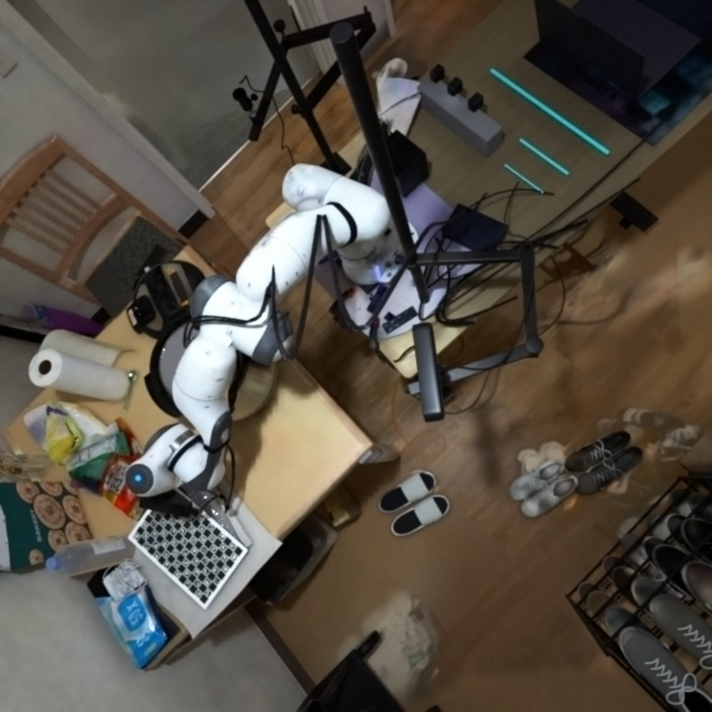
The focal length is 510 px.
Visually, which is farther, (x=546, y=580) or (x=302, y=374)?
(x=546, y=580)

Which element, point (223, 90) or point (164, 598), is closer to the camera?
point (164, 598)

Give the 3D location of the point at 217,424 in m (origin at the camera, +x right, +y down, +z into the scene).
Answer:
(-0.288, 0.143, 1.060)

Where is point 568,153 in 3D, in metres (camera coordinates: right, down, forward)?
(0.581, -0.555, 1.391)

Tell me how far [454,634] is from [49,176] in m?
2.297

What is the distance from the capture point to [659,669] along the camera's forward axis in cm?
122.2

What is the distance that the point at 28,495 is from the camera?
140.1 cm

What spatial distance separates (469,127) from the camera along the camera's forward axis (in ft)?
4.542

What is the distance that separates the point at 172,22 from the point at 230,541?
83.51 inches

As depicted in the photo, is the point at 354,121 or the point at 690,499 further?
the point at 354,121

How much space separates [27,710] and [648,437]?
2054 millimetres

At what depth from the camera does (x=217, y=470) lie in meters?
1.167

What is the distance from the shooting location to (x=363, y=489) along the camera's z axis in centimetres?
213.4

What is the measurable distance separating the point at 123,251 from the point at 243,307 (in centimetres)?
138.0

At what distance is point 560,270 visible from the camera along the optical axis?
214.1 centimetres

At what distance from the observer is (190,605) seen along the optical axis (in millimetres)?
1403

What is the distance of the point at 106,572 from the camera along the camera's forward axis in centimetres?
146.0
